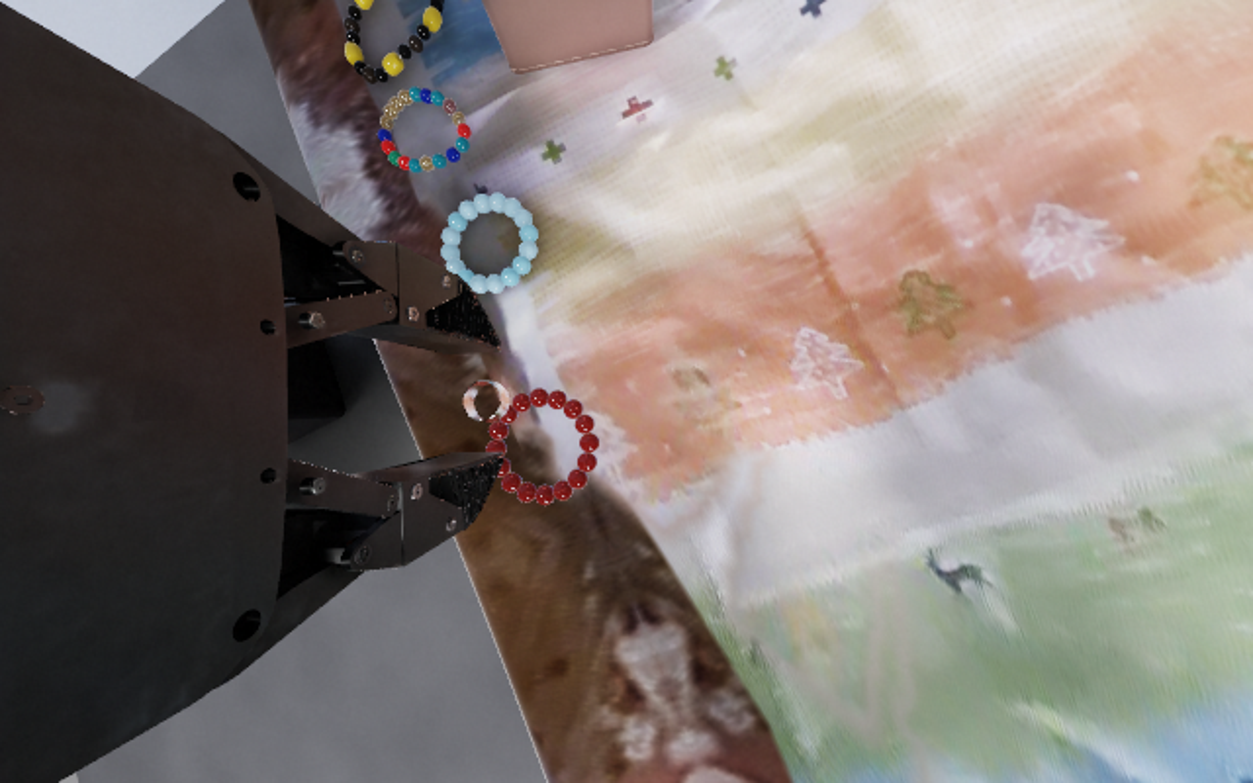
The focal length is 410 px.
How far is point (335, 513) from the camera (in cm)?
11.3
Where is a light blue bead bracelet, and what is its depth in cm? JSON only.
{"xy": [468, 210], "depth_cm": 27.8}
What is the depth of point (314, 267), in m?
0.102
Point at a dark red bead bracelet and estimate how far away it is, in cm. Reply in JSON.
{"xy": [500, 433], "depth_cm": 26.5}
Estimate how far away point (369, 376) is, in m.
0.645
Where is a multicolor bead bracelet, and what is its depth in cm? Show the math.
Pixel: (427, 163)
Edge pixels: (381, 146), (459, 113)
Span in the image = sqrt((459 - 381)**2 + (146 - 113)**2) = 85 px
True span ~ 6.2 cm
Distance from the camera = focal length * true span / span in the image = 410 * 6.2 / 85 = 29.9 cm
